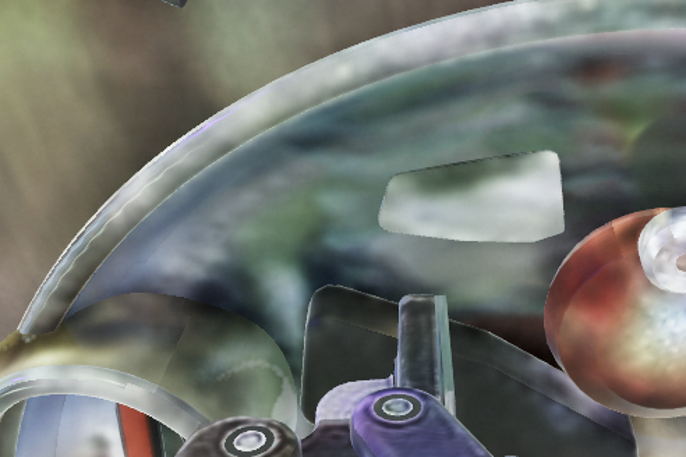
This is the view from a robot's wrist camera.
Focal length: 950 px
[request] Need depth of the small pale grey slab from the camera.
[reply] 191 millimeters
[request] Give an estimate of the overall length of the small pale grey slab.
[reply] 36 millimeters
